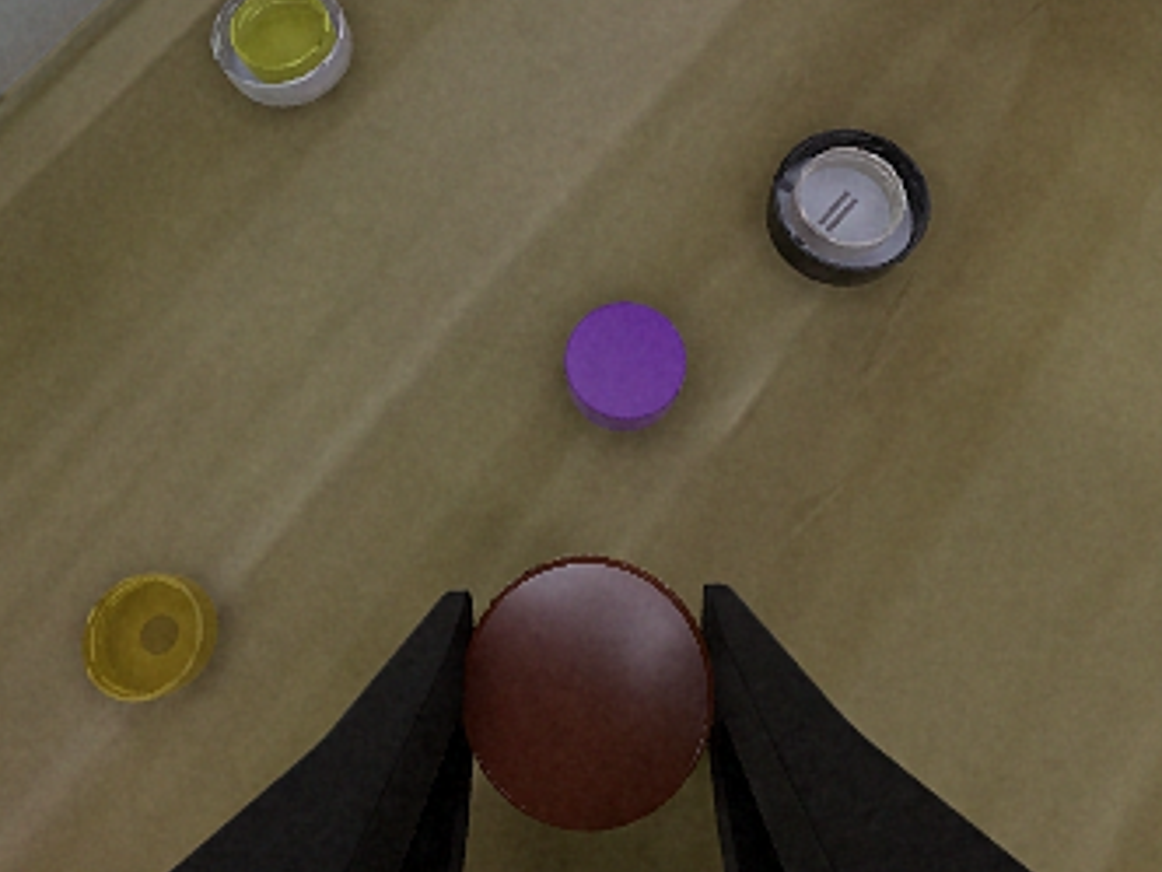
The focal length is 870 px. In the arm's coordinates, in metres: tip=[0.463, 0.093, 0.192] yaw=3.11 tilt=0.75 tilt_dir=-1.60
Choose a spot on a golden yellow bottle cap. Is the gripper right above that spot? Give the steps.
Golden yellow bottle cap: at (138, 646)
Going straight down, the gripper lands at: (593, 609)
Gap right in the picture ≈ -0.114 m
Gap up in the picture ≈ -0.006 m
Picture right, in the arm's axes = (cos(yaw), sin(yaw)) = (cos(3.11), sin(3.11)) = (-1.000, 0.032)
Picture up, in the arm's axes = (-sin(yaw), cos(yaw)) = (-0.032, -1.000)
Move = gap right × picture right + gap up × picture up = -0.114 × (-1.000, 0.032) + (-0.006) × (-0.032, -1.000) = (0.114, 0.002) m
New position = tip + move = (0.463, 0.093) + (0.114, 0.002) = (0.577, 0.095) m
Length of the move = √(0.114² + 0.002²) = 0.114 m
Lined up (within 0.02 m)? 0.114 ≥ 0.02, so no
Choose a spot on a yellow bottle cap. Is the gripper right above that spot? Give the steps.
Yellow bottle cap: at (281, 33)
Going straight down, the gripper lands at: (593, 609)
Gap right in the picture ≈ -0.093 m
Gap up in the picture ≈ 0.173 m
Picture right, in the arm's axes = (cos(yaw), sin(yaw)) = (cos(3.11), sin(3.11)) = (-1.000, 0.032)
Picture up, in the arm's axes = (-sin(yaw), cos(yaw)) = (-0.032, -1.000)
Move = gap right × picture right + gap up × picture up = -0.093 × (-1.000, 0.032) + 0.173 × (-0.032, -1.000) = (0.087, -0.176) m
New position = tip + move = (0.463, 0.093) + (0.087, -0.176) = (0.550, -0.083) m
Length of the move = √(0.087² + (-0.176)²) = 0.196 m
Lined up (within 0.02 m)? 0.196 ≥ 0.02, so no
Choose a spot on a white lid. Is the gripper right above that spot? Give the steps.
White lid: at (288, 96)
Going straight down, the gripper lands at: (593, 609)
Gap right in the picture ≈ -0.087 m
Gap up in the picture ≈ 0.148 m
Picture right, in the arm's axes = (cos(yaw), sin(yaw)) = (cos(3.11), sin(3.11)) = (-1.000, 0.032)
Picture up, in the arm's axes = (-sin(yaw), cos(yaw)) = (-0.032, -1.000)
Move = gap right × picture right + gap up × picture up = -0.087 × (-1.000, 0.032) + 0.148 × (-0.032, -1.000) = (0.082, -0.151) m
New position = tip + move = (0.463, 0.093) + (0.082, -0.151) = (0.545, -0.058) m
Length of the move = √(0.082² + (-0.151)²) = 0.172 m
Lined up (within 0.02 m)? 0.172 ≥ 0.02, so no
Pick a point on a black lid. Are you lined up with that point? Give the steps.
Black lid: at (827, 141)
Going straight down, the gripper lands at: (593, 609)
Gap right in the picture ≈ 0.072 m
Gap up in the picture ≈ 0.125 m
Picture right, in the arm's axes = (cos(yaw), sin(yaw)) = (cos(3.11), sin(3.11)) = (-1.000, 0.032)
Picture up, in the arm's axes = (-sin(yaw), cos(yaw)) = (-0.032, -1.000)
Move = gap right × picture right + gap up × picture up = 0.072 × (-1.000, 0.032) + 0.125 × (-0.032, -1.000) = (-0.076, -0.123) m
New position = tip + move = (0.463, 0.093) + (-0.076, -0.123) = (0.387, -0.030) m
Length of the move = √((-0.076)² + (-0.123)²) = 0.145 m
Lined up (within 0.02 m)? 0.145 ≥ 0.02, so no
